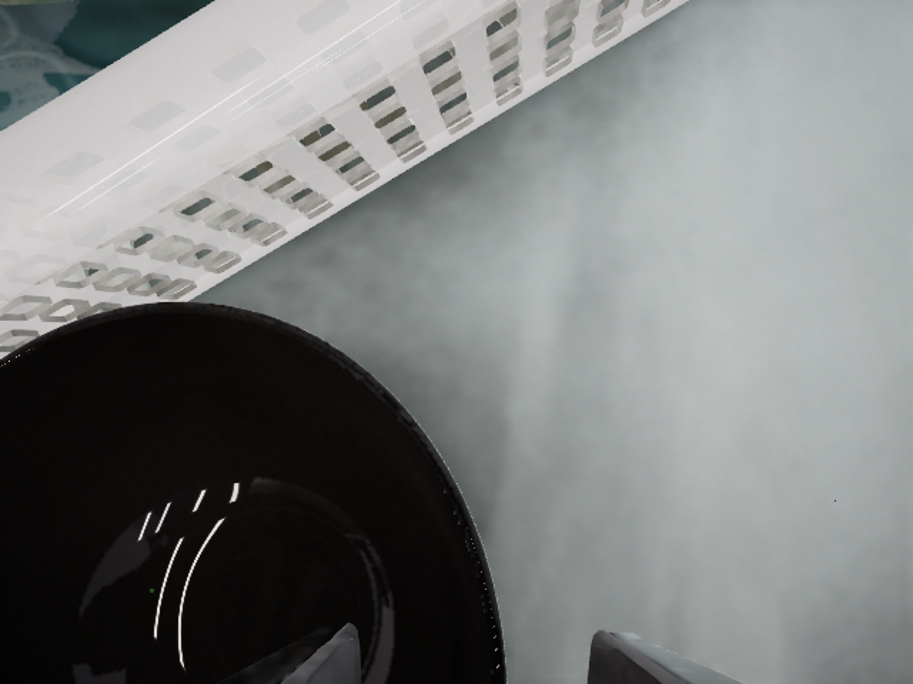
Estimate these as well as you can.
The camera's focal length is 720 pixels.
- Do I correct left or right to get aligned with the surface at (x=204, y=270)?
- Left
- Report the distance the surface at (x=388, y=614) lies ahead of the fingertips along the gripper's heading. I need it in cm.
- Around 4.2 cm
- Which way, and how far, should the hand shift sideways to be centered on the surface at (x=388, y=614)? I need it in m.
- Left: 0.016 m
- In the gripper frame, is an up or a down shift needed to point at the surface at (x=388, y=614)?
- Down
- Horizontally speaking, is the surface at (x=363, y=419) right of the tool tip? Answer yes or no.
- No
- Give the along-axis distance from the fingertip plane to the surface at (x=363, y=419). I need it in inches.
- Around 1.7 in
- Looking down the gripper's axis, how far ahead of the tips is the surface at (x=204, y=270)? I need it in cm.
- Around 8.2 cm
